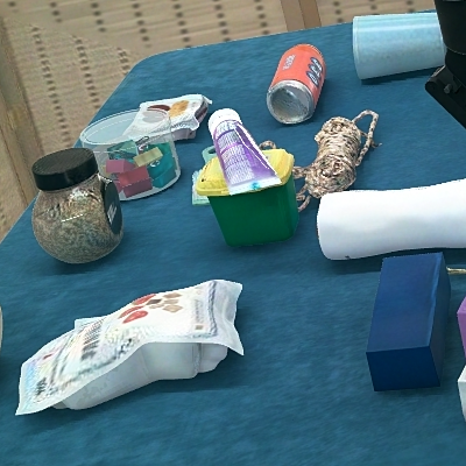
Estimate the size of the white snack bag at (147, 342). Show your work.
Real span ≈ 18.7 cm
Edges: (20, 380), (235, 317)
Span in the image = √((235 - 20)² + (380 - 317)²) = 224 px
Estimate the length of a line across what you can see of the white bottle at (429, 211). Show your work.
Real span ≈ 5.5 cm
Edges: (427, 186), (433, 247)
Span in the image = √((433 - 427)² + (247 - 186)²) = 61 px
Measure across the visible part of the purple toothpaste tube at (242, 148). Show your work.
Real span ≈ 3.9 cm
Edges: (218, 157), (257, 144)
Span in the image = √((257 - 218)² + (157 - 144)²) = 41 px
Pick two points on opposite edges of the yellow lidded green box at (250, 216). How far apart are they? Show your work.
Real span ≈ 7.9 cm
Edges: (219, 226), (296, 203)
Span in the image = √((296 - 219)² + (226 - 203)²) = 80 px
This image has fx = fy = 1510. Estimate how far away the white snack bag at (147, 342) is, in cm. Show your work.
Distance from the camera = focal length · real span / span in the image = 1510 · 18.7 / 224 = 126.1 cm
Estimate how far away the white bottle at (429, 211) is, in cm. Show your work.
Distance from the camera = focal length · real span / span in the image = 1510 · 5.5 / 61 = 136.1 cm
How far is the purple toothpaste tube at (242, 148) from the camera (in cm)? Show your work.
Distance from the camera = focal length · real span / span in the image = 1510 · 3.9 / 41 = 143.6 cm
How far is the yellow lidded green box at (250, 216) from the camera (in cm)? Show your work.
Distance from the camera = focal length · real span / span in the image = 1510 · 7.9 / 80 = 149.1 cm
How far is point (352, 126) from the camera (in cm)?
161.5
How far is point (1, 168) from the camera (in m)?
2.48
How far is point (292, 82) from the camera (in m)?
1.73
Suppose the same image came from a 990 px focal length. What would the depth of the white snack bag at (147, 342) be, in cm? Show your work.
Distance from the camera = focal length · real span / span in the image = 990 · 18.7 / 224 = 82.6 cm
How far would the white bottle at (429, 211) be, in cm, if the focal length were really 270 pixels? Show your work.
Distance from the camera = focal length · real span / span in the image = 270 · 5.5 / 61 = 24.3 cm
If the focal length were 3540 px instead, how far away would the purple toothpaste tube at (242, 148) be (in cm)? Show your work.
Distance from the camera = focal length · real span / span in the image = 3540 · 3.9 / 41 = 336.7 cm
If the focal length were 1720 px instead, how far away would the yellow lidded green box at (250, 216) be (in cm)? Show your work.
Distance from the camera = focal length · real span / span in the image = 1720 · 7.9 / 80 = 169.8 cm
